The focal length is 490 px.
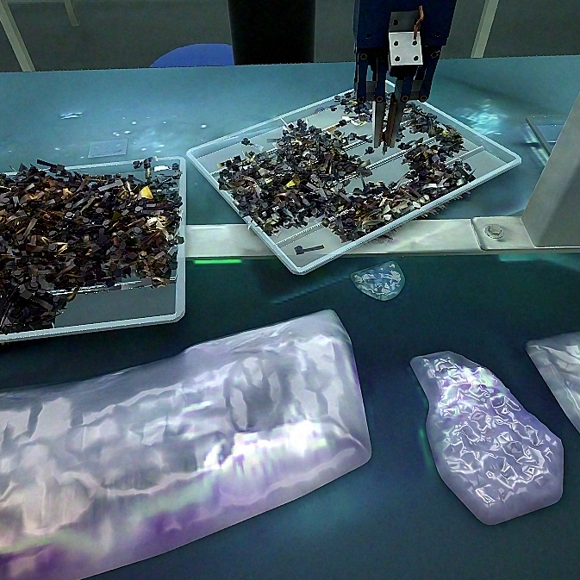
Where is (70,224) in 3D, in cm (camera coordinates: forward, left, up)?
(48.6, 22.3, 6.6)

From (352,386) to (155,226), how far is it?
258 mm

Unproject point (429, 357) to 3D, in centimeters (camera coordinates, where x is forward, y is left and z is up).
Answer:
(38.9, -11.0, -5.3)

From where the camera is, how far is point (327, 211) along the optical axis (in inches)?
19.68

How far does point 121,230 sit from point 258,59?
53.3cm

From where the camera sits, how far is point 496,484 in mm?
324

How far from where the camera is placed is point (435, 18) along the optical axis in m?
0.417

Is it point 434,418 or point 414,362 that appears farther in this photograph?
point 414,362

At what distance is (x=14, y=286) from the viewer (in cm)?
42.2

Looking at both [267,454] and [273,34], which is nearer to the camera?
[267,454]

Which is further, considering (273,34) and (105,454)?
(273,34)

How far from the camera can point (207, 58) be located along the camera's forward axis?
1.342m

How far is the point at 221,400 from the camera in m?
0.360

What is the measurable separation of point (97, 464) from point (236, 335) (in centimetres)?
14.1

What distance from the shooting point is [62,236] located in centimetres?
47.1

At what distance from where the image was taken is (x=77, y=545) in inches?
12.06

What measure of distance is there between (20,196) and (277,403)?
365 mm
